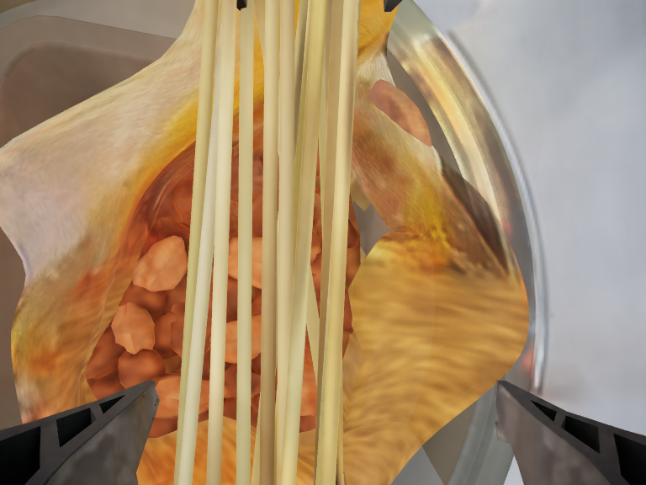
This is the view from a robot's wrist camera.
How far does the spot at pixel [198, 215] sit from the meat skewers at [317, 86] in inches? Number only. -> 1.4
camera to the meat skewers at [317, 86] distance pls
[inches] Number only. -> 5.0
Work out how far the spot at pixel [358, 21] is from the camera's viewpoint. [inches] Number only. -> 5.4
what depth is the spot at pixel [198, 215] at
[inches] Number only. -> 5.5
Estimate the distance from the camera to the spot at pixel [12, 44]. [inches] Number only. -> 11.7
